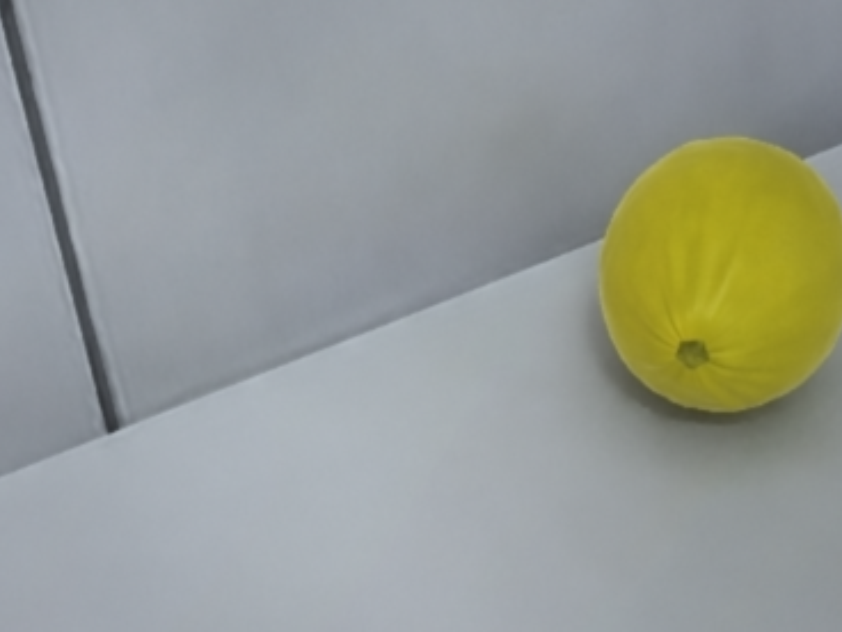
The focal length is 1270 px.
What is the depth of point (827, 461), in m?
0.308
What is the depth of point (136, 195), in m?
0.329
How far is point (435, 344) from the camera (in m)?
0.370
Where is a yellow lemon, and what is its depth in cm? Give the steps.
Location: (735, 227)
Edges: (727, 137), (727, 411)
Size in pixels = 411 − 137 = 274 px
Real size ≈ 6.8 cm
Depth = focal length × real size ÷ size in pixels = 1270 × 6.8 ÷ 274 = 31.5 cm
